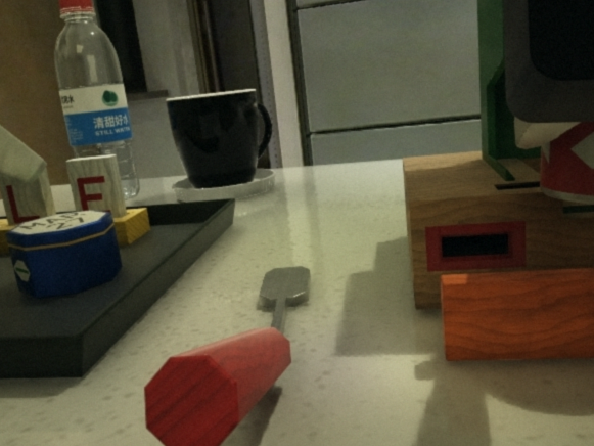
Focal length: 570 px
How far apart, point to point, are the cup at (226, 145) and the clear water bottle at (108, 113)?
0.13 m

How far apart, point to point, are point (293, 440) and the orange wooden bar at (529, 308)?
0.09 m

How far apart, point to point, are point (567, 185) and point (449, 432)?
0.09 m

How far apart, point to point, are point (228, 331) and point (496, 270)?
0.12 m

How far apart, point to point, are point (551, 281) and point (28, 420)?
0.19 m

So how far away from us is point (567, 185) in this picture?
0.20 m

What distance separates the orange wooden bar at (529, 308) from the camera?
0.20 m

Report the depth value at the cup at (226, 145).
0.54 m

